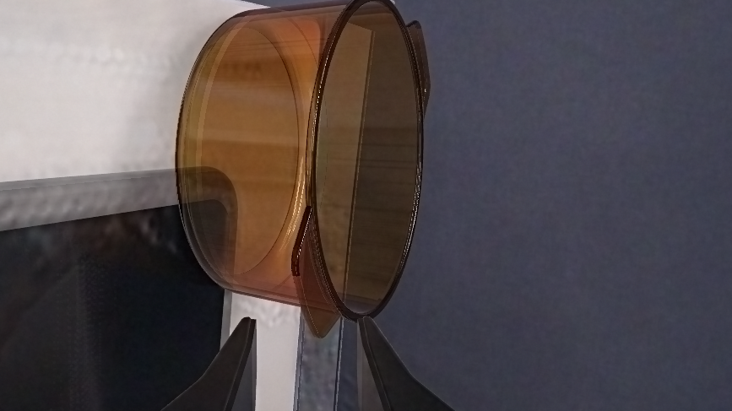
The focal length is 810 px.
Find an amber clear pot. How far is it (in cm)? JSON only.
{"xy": [283, 124], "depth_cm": 17.8}
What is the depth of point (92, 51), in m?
0.175
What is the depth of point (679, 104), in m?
0.365
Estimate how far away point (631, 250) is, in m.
0.374
